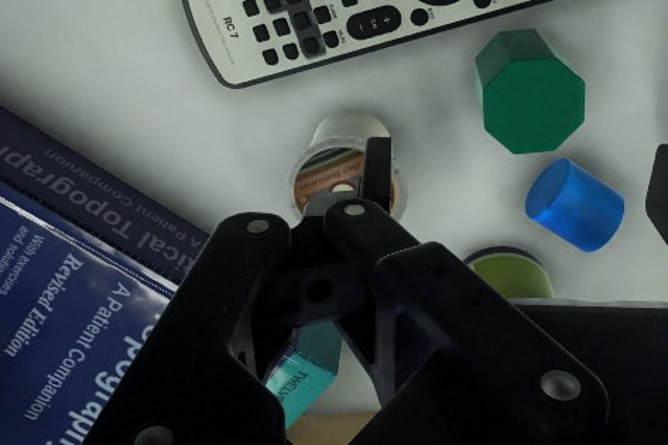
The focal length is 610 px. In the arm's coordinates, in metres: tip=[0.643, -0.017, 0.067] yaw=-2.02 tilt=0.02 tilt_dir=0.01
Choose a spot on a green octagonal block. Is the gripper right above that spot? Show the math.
Green octagonal block: at (531, 69)
Spot straight below the gripper: (493, 92)
Gap right in the image ~ 0.013 m
Gap up in the image ~ 0.010 m
Image right, in the arm's axes = (cos(yaw), sin(yaw)) = (cos(-2.02), sin(-2.02)) = (-0.434, -0.901)
Image up, in the arm's axes = (-sin(yaw), cos(yaw)) = (0.901, -0.434)
Move = gap right * image right + gap up * image up = 0.013 * (-0.434, -0.901) + 0.010 * (0.901, -0.434) = (0.003, -0.016) m
New position = tip + move = (0.643, -0.017) + (0.003, -0.016) = (0.646, -0.033) m
Distance to move = sqrt(0.003**2 + (-0.016)**2) = 0.016 m
Lined up (within 0.02 m)? 0.016 < 0.02, so yes
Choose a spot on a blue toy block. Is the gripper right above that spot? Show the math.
Blue toy block: at (593, 221)
Spot straight below the gripper: (493, 92)
Gap right in the image ~ 0.050 m
Gap up in the image ~ -0.062 m
Image right, in the arm's axes = (cos(yaw), sin(yaw)) = (cos(-2.02), sin(-2.02)) = (-0.434, -0.901)
Image up, in the arm's axes = (-sin(yaw), cos(yaw)) = (0.901, -0.434)
Move = gap right * image right + gap up * image up = 0.050 * (-0.434, -0.901) + (-0.062) * (0.901, -0.434) = (-0.078, -0.018) m
New position = tip + move = (0.643, -0.017) + (-0.078, -0.018) = (0.565, -0.035) m
Distance to move = sqrt((-0.078)**2 + (-0.018)**2) = 0.080 m
Lined up (within 0.02 m)? 0.080 >= 0.02, so no
